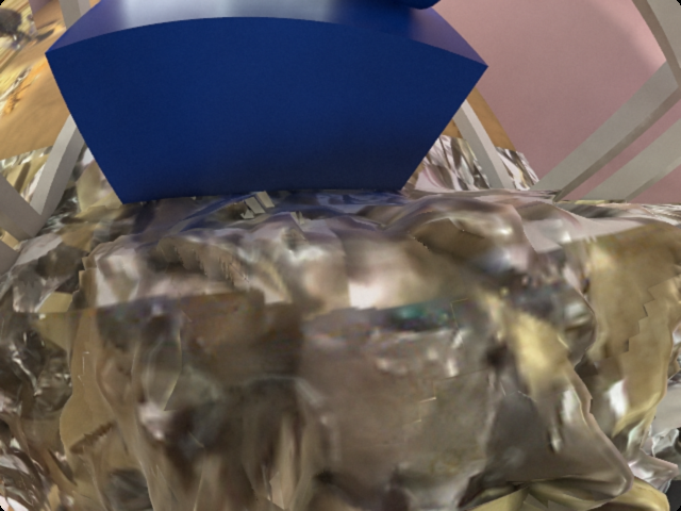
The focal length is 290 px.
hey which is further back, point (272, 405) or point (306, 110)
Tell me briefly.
Of point (272, 405) and point (306, 110), the more distant from the viewpoint is point (306, 110).
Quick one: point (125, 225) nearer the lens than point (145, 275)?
no
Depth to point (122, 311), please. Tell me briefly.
The z-distance from the camera to point (122, 311) is 19.9 centimetres.
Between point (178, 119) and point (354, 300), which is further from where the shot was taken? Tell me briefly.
Ranking point (354, 300) and point (178, 119) by depth, the farther comes out as point (178, 119).
